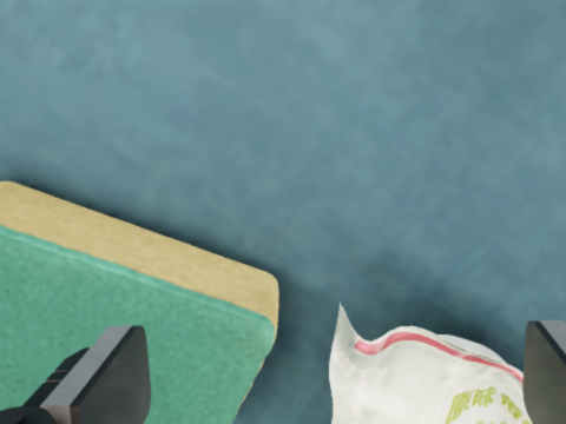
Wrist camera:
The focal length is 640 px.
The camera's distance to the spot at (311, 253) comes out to 223mm.
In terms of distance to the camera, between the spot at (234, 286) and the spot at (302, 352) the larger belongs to the spot at (302, 352).
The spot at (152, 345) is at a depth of 201mm.
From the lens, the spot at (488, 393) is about 211mm away.
